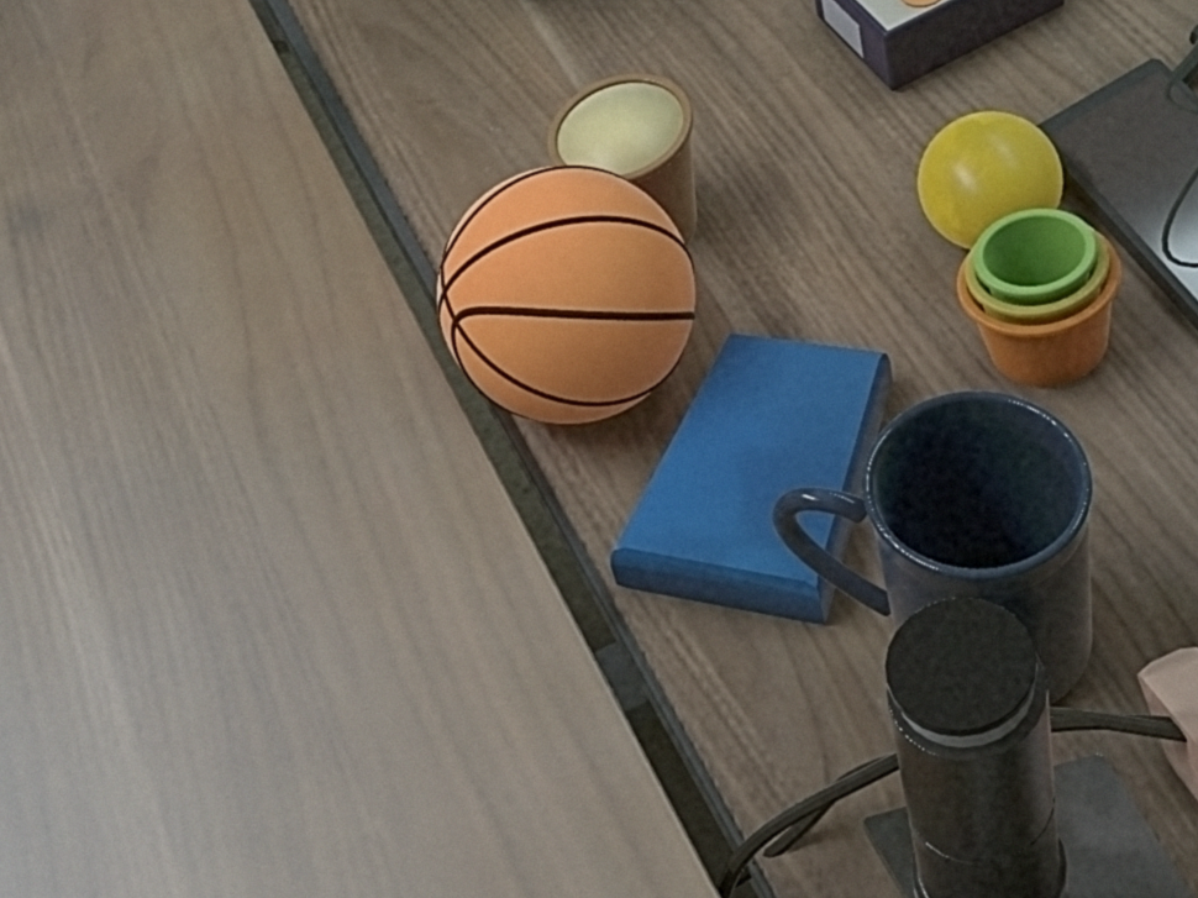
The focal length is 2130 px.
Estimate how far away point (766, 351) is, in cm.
91.8
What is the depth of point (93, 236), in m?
1.004
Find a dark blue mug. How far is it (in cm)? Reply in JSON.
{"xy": [930, 505], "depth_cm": 82.1}
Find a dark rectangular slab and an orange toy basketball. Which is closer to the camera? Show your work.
Dark rectangular slab: pixel (1124, 174), depth ≈ 96.9 cm
Orange toy basketball: pixel (590, 269), depth ≈ 86.3 cm
Comparison: 86.3 < 96.9
Closer: orange toy basketball
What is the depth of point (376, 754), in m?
0.797
